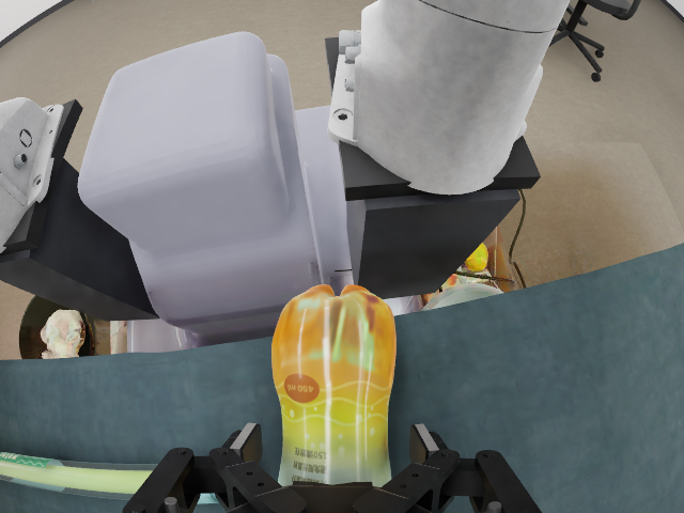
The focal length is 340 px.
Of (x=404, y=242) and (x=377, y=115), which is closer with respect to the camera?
(x=377, y=115)

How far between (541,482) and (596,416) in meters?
0.07

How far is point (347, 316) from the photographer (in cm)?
16.4

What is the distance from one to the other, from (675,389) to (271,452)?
374mm

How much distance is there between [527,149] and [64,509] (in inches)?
21.09

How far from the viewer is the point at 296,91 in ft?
4.13

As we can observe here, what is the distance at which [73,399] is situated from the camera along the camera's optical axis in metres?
0.21

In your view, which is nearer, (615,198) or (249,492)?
(249,492)

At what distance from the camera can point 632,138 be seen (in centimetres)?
120.9

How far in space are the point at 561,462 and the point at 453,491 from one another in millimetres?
149

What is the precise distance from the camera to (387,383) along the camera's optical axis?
168 mm

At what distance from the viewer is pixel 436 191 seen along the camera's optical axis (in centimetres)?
25.0

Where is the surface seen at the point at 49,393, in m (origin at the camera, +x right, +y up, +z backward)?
(-0.264, -0.124, -0.207)

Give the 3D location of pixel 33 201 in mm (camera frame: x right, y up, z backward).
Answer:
(-333, 59, -255)

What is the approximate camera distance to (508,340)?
22.4cm

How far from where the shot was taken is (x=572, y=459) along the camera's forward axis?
0.19m

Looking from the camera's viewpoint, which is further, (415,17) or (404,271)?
(404,271)
